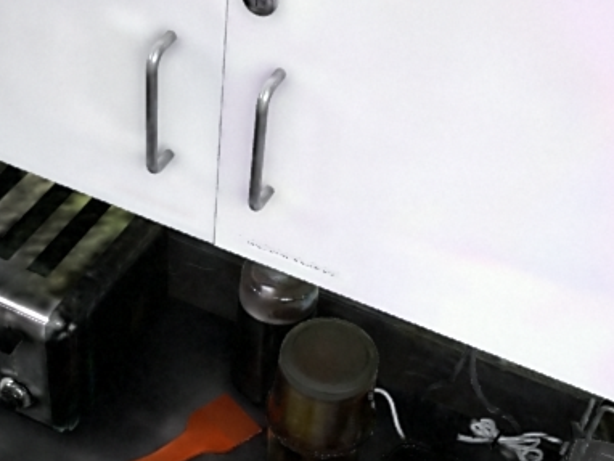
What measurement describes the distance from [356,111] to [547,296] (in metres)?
0.181

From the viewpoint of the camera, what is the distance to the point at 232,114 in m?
0.838

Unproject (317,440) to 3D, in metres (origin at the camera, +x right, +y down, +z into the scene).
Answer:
(0.010, 0.210, 1.203)

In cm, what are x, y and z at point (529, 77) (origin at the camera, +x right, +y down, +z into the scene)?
(13.1, -9.0, 71.9)

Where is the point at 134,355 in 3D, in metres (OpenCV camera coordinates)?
(-0.203, 0.148, 1.431)

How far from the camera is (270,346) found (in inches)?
52.21

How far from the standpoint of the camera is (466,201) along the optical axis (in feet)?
2.617

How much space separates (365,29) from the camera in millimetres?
748

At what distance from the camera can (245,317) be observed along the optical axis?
1.320m

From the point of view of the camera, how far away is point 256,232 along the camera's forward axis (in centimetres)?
90.1

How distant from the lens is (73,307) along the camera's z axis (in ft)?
4.041

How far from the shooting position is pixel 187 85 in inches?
32.99

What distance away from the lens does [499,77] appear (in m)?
0.728
